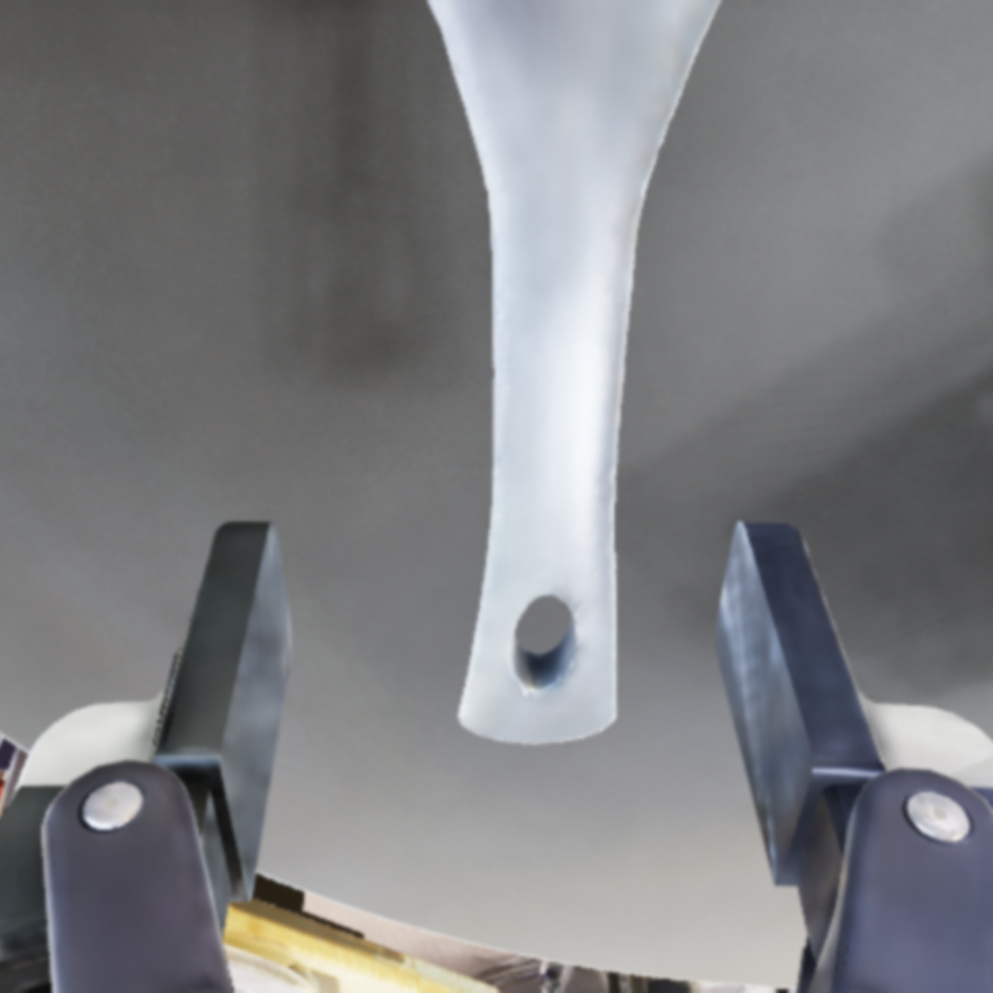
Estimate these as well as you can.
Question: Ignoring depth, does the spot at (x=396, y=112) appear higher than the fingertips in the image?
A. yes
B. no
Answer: A

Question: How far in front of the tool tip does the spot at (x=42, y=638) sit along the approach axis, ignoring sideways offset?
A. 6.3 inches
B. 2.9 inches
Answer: A

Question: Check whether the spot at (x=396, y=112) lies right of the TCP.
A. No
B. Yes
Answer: A

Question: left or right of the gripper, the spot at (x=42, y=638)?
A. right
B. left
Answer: B

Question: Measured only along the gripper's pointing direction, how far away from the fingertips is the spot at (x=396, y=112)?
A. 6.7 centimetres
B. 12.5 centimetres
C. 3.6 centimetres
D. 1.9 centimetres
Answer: B

